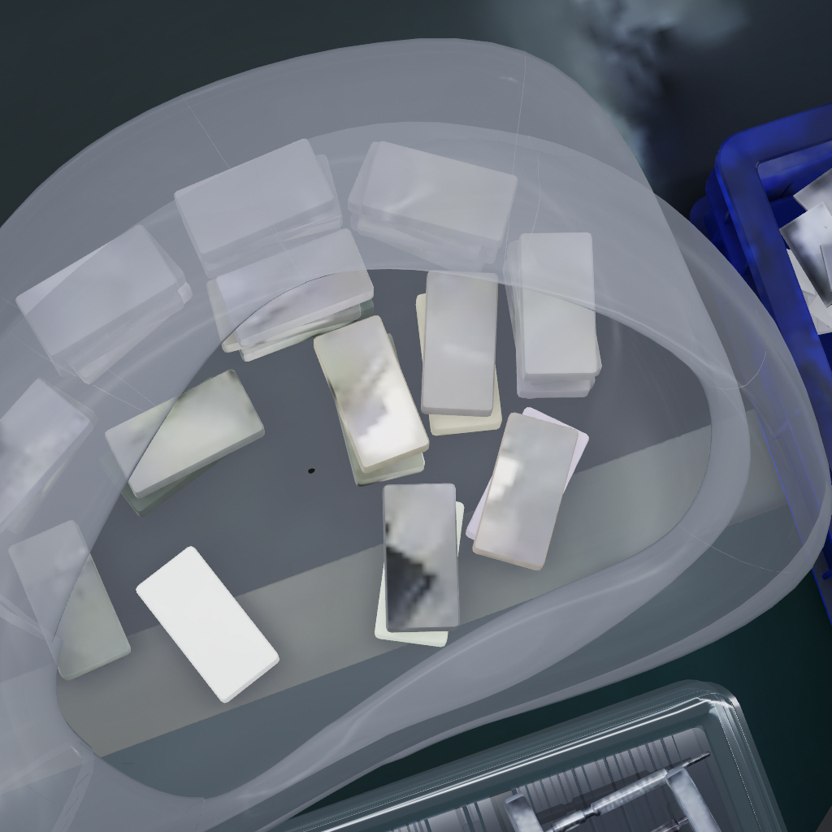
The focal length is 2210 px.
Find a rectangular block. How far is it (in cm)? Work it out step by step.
Pixel: (454, 326)
Opposite edges: (424, 342), (495, 346)
Apparent size = √((495 − 424)² + (346 − 342)²) = 71 px
Real size ≈ 2.9 cm
Distance = focal length × real size / apparent size = 2210 × 2.9 / 71 = 90.3 cm
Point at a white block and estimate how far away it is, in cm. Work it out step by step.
Pixel: (197, 612)
Opposite edges: (163, 566), (253, 682)
Apparent size = √((253 − 163)² + (682 − 566)²) = 147 px
Real size ≈ 5.9 cm
Distance = focal length × real size / apparent size = 2210 × 5.9 / 147 = 88.7 cm
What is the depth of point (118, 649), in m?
0.885
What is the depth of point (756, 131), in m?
0.861
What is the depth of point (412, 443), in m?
0.892
